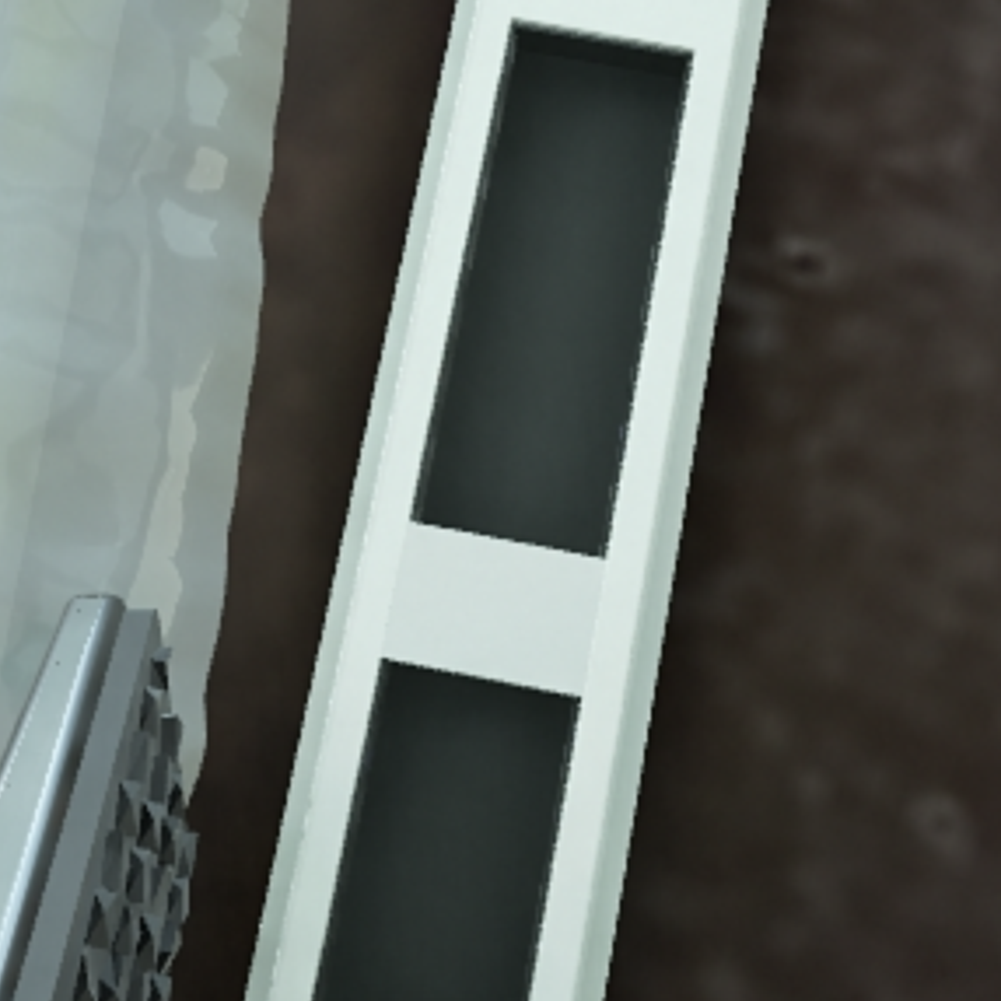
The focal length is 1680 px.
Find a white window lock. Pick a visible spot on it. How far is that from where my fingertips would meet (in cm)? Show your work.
Where the fingertips would meet: pixel (672, 738), depth ≈ 11.9 cm
White window lock: pixel (523, 596), depth ≈ 12.3 cm
Ahead = object depth - fingertip depth = 12.3 - 11.9 = 0.4 cm
Right of the fingertips ≈ -1.0 cm
Down from the fingertips ≈ -0.9 cm
Distance = √(ahead² + right² + down²) = √(0.4² + (-1.0)² + (-0.9)²) = 1.4 cm
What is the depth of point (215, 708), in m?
0.139
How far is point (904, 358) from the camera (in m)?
0.145
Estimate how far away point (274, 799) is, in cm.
13.7
